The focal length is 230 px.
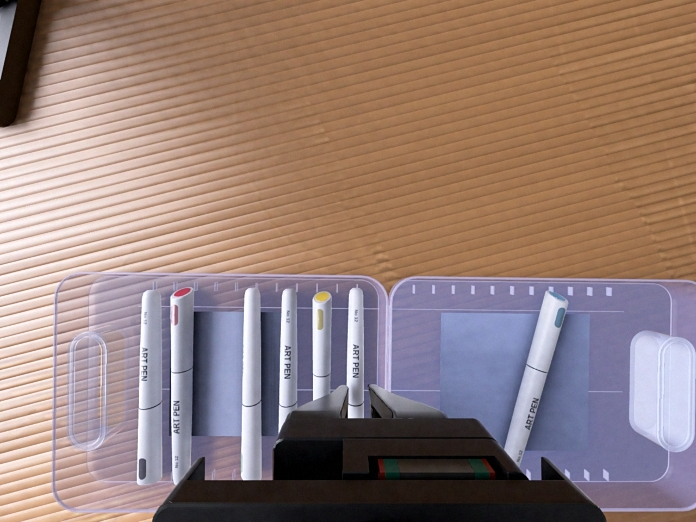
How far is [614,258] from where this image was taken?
17.0cm

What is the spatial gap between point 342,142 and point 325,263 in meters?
0.089

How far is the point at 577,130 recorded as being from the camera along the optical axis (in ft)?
0.555

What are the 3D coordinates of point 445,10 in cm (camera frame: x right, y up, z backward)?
(7.1, 18.4, -16.8)

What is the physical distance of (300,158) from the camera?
0.545ft

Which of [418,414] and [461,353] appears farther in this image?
[461,353]

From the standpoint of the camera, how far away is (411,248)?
0.549 feet

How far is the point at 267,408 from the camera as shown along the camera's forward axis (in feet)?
0.537

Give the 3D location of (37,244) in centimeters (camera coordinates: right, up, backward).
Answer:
(-22.2, 1.2, -16.3)

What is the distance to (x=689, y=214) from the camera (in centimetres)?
17.1

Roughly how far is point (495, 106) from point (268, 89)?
167 millimetres

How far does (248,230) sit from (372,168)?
10.1 centimetres

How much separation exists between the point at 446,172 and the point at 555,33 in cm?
13.1

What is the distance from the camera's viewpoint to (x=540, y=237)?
16.9 cm

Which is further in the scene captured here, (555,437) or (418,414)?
(555,437)

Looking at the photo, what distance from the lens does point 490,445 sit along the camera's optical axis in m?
0.065

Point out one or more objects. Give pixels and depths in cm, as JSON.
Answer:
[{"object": "marker", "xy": [353, 350], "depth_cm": 15.3}]
